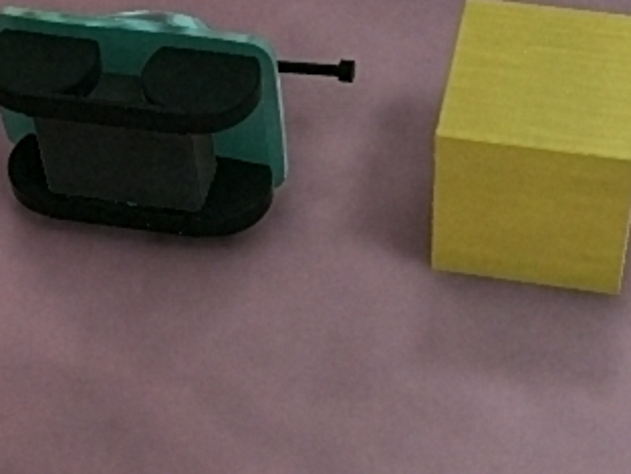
For this image, determine the depth of the spot at (613, 65).
a: 28.7 cm b: 15.9 cm
a
Guess how far the spot at (563, 188) is from the lens.
a: 18.6 cm b: 28.1 cm
b
The spot at (71, 81) is how far from the yellow block at pixel (541, 113)?
a: 7.8 cm b: 3.6 cm
a
For this image, determine the depth of the yellow block at pixel (541, 113).
a: 18.2 cm b: 28.0 cm
b
At what distance from the camera does the spot at (156, 49) appear?
a: 29.5 cm b: 15.6 cm
a
